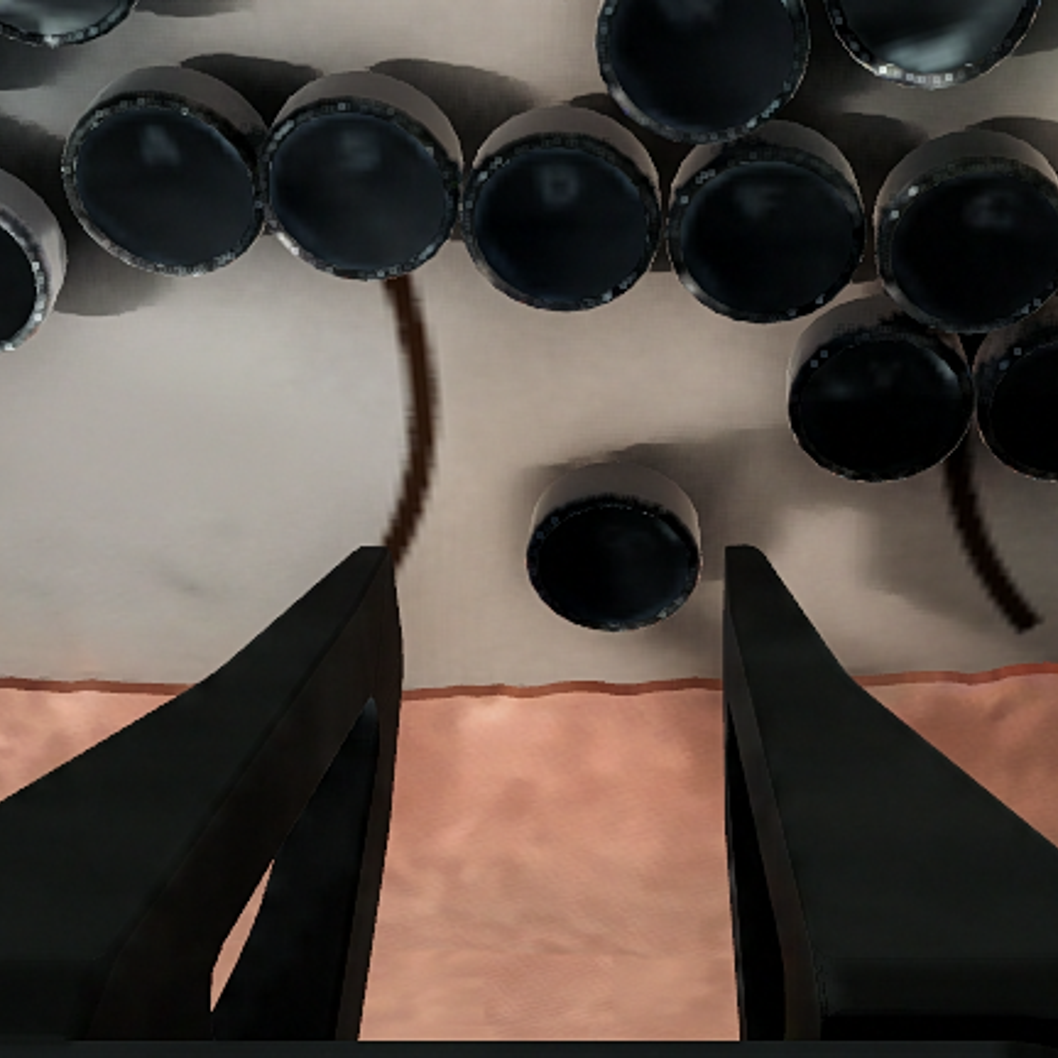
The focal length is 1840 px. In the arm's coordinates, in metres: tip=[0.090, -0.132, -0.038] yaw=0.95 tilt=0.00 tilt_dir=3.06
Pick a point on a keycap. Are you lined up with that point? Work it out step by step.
Keycap: at (189, 128)
Going straight down, the gripper lands at: (564, 562)
Error right in the image ≈ -0.028 m
Error up in the image ≈ 0.045 m
Image right, in the arm's axes = (cos(yaw), sin(yaw)) = (cos(0.95), sin(0.95)) = (0.582, 0.813)
Image up, in the arm's axes = (-sin(yaw), cos(yaw)) = (-0.813, 0.582)
Move = error right · image right + error up · image up = -0.028 · (0.582, 0.813) + 0.045 · (-0.813, 0.582) = (-0.053, 0.003) m
New position = tip + move = (0.090, -0.132) + (-0.053, 0.003) = (0.037, -0.129) m
Length of the move = √((-0.053)² + 0.003²) = 0.053 m
Lined up (within 0.02 m)? 0.053 ≥ 0.02, so no
